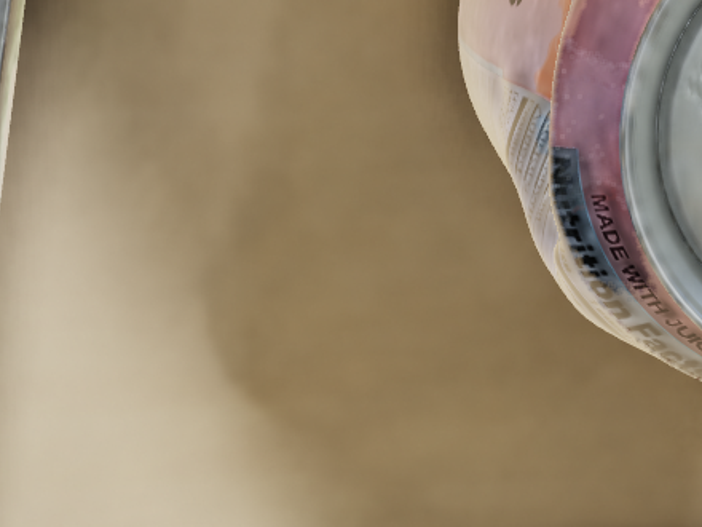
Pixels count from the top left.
7 in — is point (x=535, y=363) closer than that to the camera? True or false?

False

Point (x=248, y=82) is how far from the camera?

12.2 in

Work out whether point (x=16, y=269) or point (x=650, y=214) is the more distant one.

Point (x=16, y=269)

What's the camera depth reading for point (x=216, y=262)?

12.5 in

What's the straight distance from point (x=66, y=206) over to point (x=535, y=363)?

3.3 in

please estimate depth for point (x=66, y=206)

12.4 in

Point (x=650, y=214) and point (x=220, y=37): distance?

5.1 in

I need the actual distance from point (x=216, y=262) to point (x=16, y=269), not the on-screen one.

1.3 in

